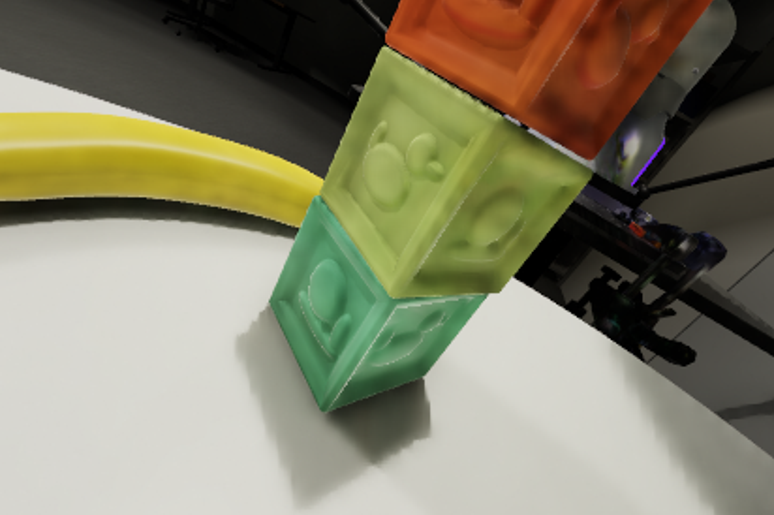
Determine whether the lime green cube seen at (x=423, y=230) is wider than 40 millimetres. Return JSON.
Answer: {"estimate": true}
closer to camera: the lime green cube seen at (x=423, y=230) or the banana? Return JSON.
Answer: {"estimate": "lime green cube"}
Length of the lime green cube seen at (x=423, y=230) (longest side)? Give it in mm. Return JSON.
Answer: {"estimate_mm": 73}
